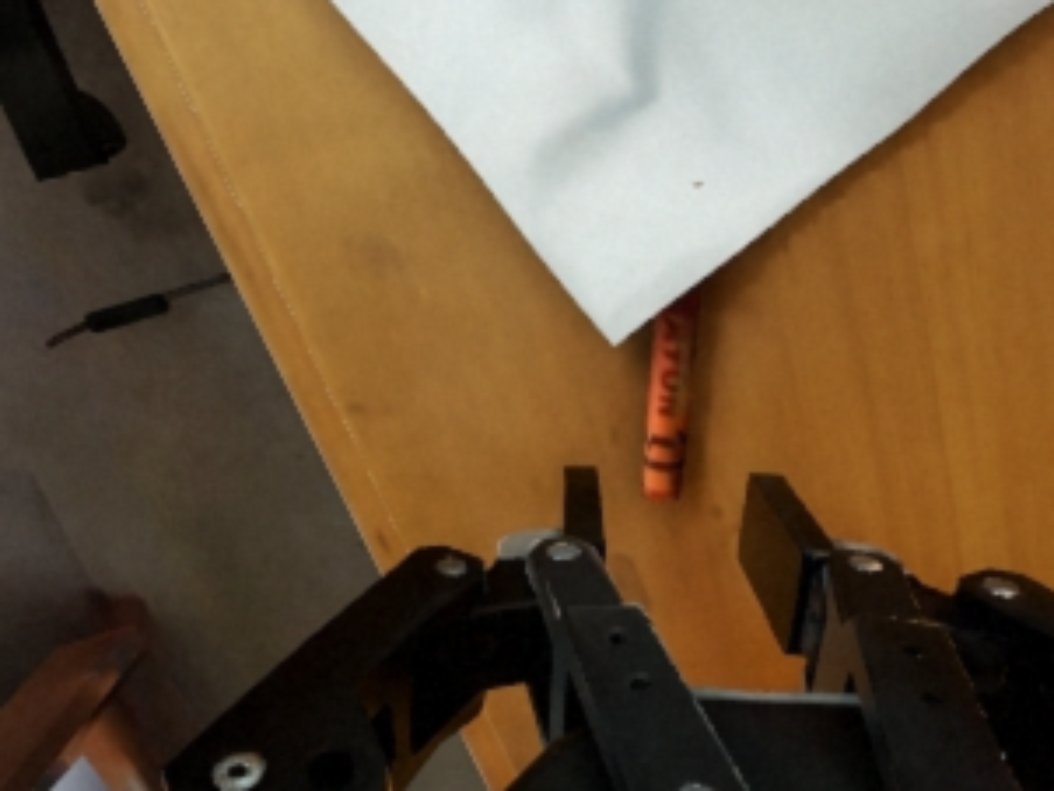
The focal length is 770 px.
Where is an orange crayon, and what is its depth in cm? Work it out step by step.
Position in the image: (670, 456)
Opposite edges: (658, 503), (680, 294)
Span in pixels = √((680 − 658)² + (503 − 294)²) = 210 px
Actual span ≈ 5.1 cm
Distance from the camera = focal length × actual span ÷ span in pixels = 770 × 5.1 ÷ 210 = 18.7 cm
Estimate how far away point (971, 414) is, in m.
0.19
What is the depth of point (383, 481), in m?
0.20
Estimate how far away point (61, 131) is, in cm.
74.0
